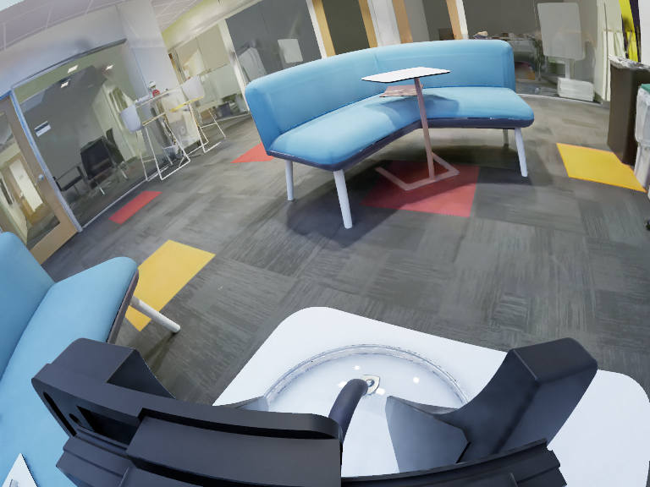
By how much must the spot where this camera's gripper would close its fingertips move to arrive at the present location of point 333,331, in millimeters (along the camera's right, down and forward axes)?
(7, -5, 119)

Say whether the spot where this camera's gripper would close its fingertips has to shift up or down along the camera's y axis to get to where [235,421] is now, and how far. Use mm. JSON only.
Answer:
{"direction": "up", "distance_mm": 62}

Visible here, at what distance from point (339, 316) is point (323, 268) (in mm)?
1012

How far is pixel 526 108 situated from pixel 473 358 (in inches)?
63.94

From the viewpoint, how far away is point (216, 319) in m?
1.186

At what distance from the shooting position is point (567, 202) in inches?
46.84

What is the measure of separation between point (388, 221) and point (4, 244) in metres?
1.800

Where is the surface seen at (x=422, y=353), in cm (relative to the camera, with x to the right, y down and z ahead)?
(8.0, 9.0, 22.0)

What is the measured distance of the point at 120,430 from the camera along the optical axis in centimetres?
3.7

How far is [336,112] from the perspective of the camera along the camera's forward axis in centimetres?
167.0

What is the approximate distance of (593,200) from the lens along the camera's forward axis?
1.136m

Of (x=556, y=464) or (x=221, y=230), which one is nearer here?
(x=556, y=464)

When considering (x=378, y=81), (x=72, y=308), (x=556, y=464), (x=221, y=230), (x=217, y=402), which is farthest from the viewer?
(x=221, y=230)

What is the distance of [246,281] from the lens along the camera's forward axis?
133.7 cm

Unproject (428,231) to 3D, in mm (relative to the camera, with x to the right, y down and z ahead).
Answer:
(479, -57, 1306)

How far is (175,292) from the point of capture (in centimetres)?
140.6

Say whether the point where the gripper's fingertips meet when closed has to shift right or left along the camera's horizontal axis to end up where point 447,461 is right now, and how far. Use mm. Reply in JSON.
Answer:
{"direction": "right", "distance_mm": 34}

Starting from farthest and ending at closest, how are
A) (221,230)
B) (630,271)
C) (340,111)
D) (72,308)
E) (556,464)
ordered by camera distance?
1. (221,230)
2. (340,111)
3. (630,271)
4. (72,308)
5. (556,464)

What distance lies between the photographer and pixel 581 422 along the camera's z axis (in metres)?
0.127

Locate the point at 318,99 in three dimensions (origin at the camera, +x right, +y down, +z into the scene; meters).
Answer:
(-0.038, -0.862, 1.620)

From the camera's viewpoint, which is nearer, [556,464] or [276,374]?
[556,464]

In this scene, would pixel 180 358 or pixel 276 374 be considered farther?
pixel 180 358

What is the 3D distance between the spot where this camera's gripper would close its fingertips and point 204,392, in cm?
98.1

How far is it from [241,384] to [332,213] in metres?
1.426

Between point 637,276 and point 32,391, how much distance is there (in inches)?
83.64

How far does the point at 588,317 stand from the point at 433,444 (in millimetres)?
1110

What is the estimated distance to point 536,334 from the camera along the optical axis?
759 mm
